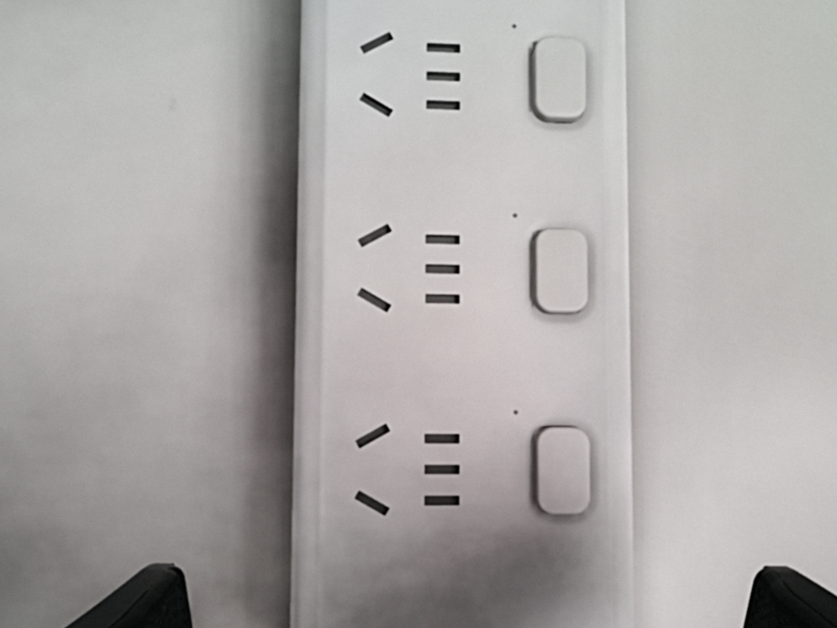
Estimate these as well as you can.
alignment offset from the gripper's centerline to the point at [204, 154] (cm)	6.3 to the left and 6.8 up
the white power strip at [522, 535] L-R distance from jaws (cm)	1.2 to the right
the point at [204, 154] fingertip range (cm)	12.7
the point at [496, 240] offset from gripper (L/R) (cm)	0.7 to the right
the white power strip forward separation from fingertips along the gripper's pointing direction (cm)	3.0
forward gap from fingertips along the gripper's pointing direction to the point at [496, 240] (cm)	5.5
